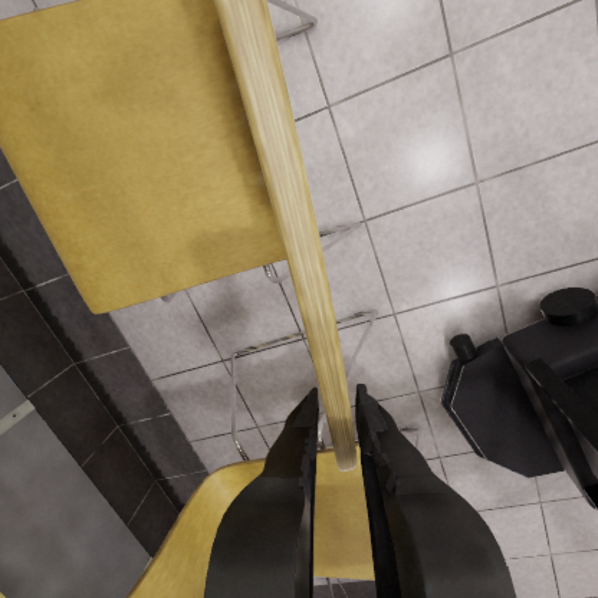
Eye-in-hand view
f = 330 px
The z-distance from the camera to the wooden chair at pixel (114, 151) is 0.465m.
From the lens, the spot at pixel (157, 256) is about 0.520m away.
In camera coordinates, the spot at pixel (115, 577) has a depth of 1.203m.
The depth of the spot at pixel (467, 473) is 1.178m.
